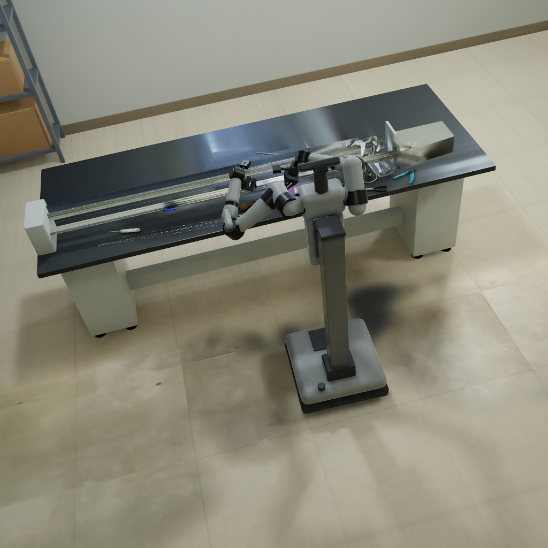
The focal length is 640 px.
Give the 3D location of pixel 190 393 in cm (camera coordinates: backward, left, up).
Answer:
(-371.8, 48.5, -68.9)

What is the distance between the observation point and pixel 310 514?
3.138 metres

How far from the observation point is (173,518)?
3197 mm

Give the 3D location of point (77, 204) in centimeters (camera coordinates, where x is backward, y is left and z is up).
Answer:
(-342.8, 104.9, 37.0)

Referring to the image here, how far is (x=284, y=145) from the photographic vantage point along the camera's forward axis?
12.608 feet

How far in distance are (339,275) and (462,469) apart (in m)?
1.208

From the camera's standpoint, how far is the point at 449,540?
2.980 meters

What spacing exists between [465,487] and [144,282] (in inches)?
88.13

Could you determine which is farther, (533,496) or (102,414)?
(102,414)

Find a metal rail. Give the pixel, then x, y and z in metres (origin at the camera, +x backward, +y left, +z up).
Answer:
(222,179), at (-3.463, 0.278, 0.512)

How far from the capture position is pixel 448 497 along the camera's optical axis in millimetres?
3124

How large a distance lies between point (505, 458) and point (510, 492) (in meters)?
0.179

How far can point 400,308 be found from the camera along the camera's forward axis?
3.994 metres

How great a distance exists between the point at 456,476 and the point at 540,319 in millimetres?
1179

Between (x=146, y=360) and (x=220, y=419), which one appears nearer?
(x=220, y=419)

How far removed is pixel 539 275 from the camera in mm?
4063

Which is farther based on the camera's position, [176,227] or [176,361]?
[176,361]

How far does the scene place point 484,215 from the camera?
14.791 ft
